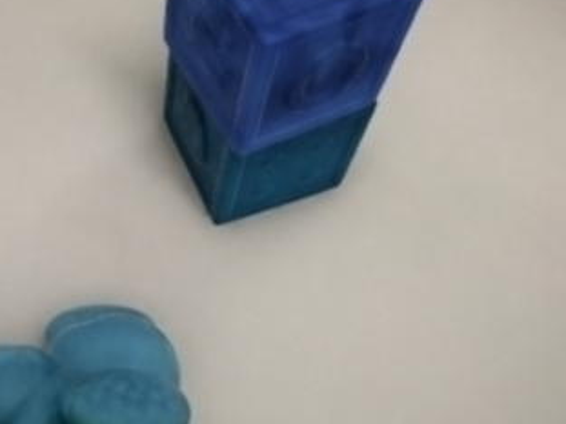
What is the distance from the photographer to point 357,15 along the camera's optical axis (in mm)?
206

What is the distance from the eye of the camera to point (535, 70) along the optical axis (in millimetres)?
355

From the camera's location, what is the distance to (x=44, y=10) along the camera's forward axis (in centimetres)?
32.2

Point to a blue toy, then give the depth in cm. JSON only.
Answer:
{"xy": [115, 361], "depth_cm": 21.5}

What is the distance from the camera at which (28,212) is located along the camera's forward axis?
0.27 metres

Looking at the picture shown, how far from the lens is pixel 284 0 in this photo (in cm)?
20.2

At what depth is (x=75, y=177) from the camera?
284 mm

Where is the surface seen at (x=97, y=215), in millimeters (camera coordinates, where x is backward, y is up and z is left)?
(-279, -1, 70)

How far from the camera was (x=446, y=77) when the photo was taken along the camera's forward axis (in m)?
0.34

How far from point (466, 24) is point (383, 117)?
0.07 meters

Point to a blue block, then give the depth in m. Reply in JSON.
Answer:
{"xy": [283, 13], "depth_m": 0.200}

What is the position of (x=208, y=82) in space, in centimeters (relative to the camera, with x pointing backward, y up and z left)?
(-23.7, 4.1, 2.4)

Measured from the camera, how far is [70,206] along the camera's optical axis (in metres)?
0.28
